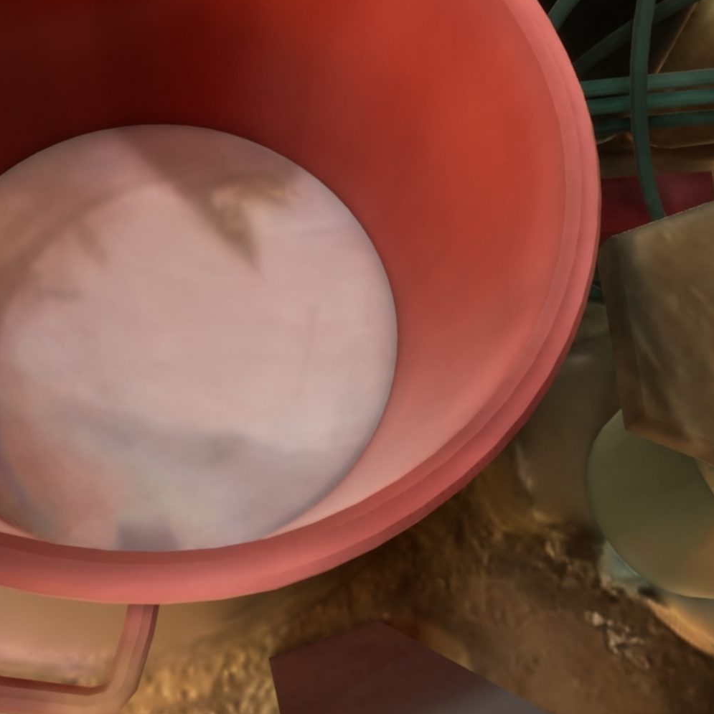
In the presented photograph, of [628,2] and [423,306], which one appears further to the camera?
[628,2]

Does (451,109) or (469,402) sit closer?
(469,402)

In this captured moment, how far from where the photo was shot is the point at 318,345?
75.5cm

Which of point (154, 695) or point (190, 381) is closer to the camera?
point (190, 381)

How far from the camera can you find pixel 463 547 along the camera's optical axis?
0.86 meters

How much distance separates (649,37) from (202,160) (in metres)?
0.44

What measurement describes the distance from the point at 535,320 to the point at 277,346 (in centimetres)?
32.9

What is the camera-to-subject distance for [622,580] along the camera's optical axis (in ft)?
2.84

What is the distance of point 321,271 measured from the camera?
785 mm

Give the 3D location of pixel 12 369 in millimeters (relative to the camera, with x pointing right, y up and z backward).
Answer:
(-294, -10, -693)

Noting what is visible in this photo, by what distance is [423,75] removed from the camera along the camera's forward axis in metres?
0.65

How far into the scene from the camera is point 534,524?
877mm

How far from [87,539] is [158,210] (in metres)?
0.31

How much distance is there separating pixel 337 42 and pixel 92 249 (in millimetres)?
288

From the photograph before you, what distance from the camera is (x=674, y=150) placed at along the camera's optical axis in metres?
1.10

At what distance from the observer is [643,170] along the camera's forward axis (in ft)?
2.77

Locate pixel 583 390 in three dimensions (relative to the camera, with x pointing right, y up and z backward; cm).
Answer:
(26.2, -3.8, -94.4)
